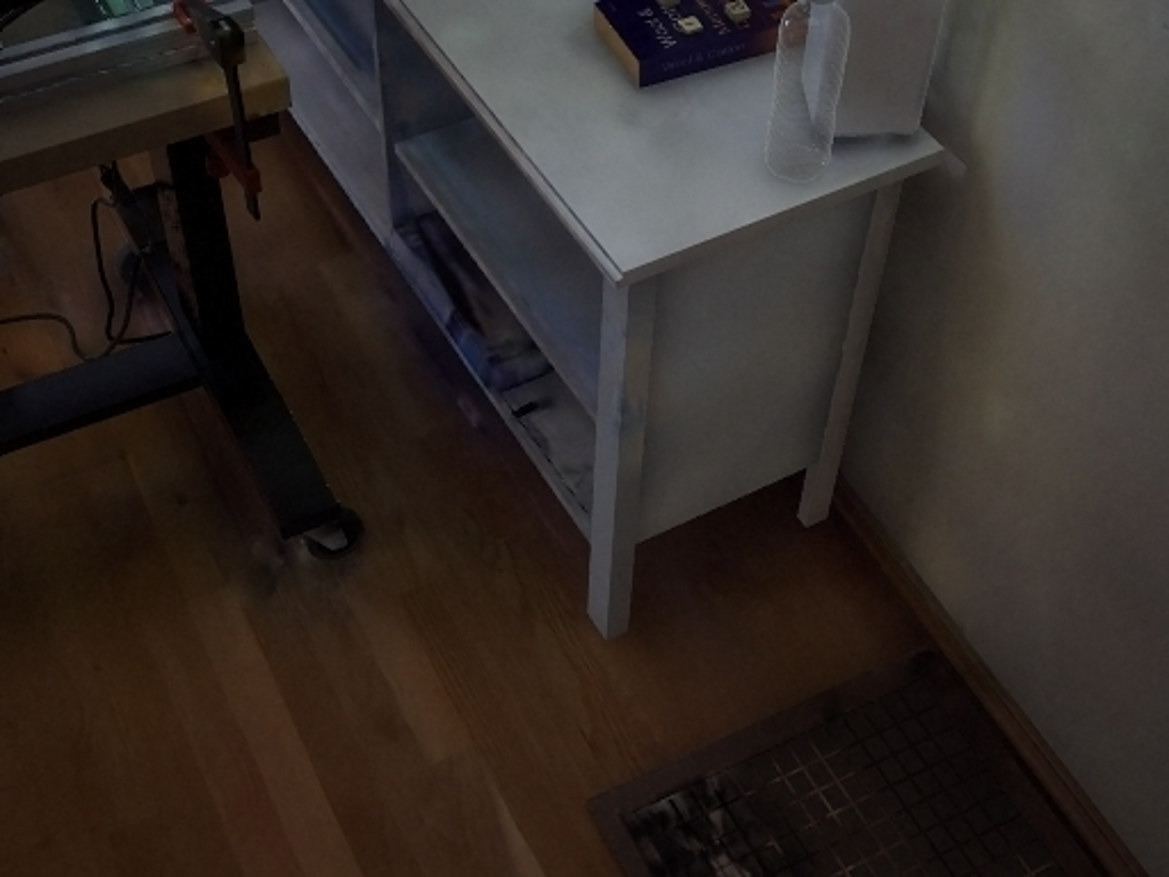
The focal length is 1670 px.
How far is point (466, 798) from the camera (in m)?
1.82
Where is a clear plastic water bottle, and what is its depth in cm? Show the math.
Position in the image: (807, 76)
Opposite edges: (774, 87), (839, 95)
Apparent size = √((839 - 774)² + (95 - 87)²) = 65 px
Real size ≈ 5.8 cm
Depth = focal length · real size / apparent size = 1670 · 5.8 / 65 = 149.0 cm
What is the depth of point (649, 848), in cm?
178.4
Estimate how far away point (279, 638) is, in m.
1.95
